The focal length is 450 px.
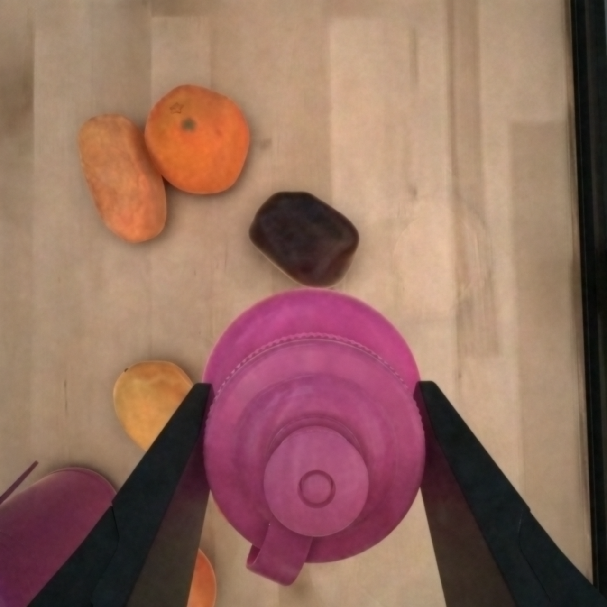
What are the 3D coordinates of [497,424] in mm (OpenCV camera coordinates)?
(148, 92, 341)

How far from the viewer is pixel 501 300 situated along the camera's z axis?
1.130 feet

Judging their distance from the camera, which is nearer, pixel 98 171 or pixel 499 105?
pixel 98 171

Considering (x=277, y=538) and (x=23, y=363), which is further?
(x=23, y=363)

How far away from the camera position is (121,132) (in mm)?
303

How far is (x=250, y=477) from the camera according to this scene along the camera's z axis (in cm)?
8.7

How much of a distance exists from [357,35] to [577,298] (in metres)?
0.268

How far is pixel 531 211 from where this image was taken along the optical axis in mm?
347

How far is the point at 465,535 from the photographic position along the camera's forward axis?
0.265 ft

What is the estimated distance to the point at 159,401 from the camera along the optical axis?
0.295m

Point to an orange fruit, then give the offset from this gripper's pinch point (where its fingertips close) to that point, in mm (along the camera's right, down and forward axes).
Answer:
[208, 129], offset (-64, -137, 178)

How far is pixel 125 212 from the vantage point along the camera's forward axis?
0.983 feet

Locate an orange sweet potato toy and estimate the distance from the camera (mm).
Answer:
(126,214), 300 mm

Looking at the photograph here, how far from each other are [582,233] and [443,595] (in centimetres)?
29.4

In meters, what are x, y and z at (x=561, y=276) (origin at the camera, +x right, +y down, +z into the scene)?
(0.199, -0.021, 0.345)

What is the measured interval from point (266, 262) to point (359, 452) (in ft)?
0.896

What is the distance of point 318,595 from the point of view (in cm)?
33.7

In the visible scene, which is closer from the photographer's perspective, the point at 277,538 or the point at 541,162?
the point at 277,538

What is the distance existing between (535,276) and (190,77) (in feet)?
1.019
